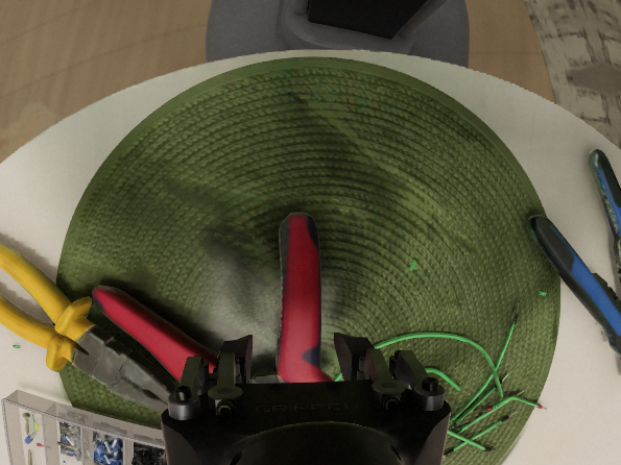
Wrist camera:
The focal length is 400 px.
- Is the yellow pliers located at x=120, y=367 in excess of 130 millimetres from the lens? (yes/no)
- Yes.
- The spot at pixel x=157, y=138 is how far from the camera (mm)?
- The depth is 236 millimetres.
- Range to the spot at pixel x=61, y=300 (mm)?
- Maybe 218 millimetres.
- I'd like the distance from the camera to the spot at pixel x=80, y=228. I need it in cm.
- Close to 23.4 centimetres.
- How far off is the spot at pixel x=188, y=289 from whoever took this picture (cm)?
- Roughly 24.3 centimetres.
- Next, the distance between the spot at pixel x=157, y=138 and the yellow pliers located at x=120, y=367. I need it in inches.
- About 5.8 inches, straight-line.
